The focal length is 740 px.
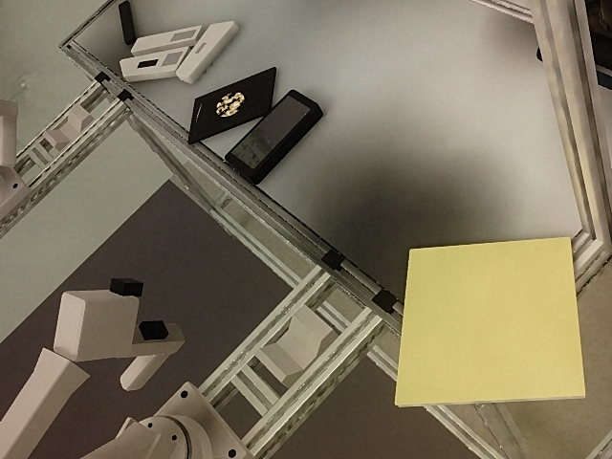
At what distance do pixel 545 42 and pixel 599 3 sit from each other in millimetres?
455

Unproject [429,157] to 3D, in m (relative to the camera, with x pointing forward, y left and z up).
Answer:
(1.000, -0.168, 0.098)

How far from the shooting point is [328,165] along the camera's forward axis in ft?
3.504

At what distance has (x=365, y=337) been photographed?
0.894 meters

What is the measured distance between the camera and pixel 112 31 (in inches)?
59.85

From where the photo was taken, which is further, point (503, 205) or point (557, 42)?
point (503, 205)

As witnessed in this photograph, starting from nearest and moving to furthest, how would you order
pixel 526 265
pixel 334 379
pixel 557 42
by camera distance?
pixel 557 42 → pixel 526 265 → pixel 334 379

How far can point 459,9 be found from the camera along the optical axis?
3.722ft

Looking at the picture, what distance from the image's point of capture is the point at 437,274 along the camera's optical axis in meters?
0.885

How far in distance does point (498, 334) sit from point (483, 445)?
2.162ft

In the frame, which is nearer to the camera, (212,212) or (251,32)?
(251,32)

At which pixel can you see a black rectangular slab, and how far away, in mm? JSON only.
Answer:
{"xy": [295, 110], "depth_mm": 1126}

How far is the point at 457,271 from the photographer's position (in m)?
0.877

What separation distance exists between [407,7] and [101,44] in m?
0.664

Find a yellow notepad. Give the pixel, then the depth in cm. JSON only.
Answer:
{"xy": [526, 325], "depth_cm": 80.5}

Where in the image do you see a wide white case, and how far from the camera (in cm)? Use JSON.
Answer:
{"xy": [163, 62], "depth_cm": 135.3}

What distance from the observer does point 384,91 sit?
1.104 metres

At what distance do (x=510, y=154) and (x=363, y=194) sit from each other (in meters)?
0.200

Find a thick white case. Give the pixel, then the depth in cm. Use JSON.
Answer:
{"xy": [206, 51], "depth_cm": 131.1}

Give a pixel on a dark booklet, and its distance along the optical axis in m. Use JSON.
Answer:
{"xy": [232, 99], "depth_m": 1.227}

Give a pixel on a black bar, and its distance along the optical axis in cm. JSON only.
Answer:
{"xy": [130, 33], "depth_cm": 146.6}

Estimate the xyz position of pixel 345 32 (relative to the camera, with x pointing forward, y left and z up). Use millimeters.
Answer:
(1215, -65, 325)

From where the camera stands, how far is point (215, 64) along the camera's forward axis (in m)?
1.313
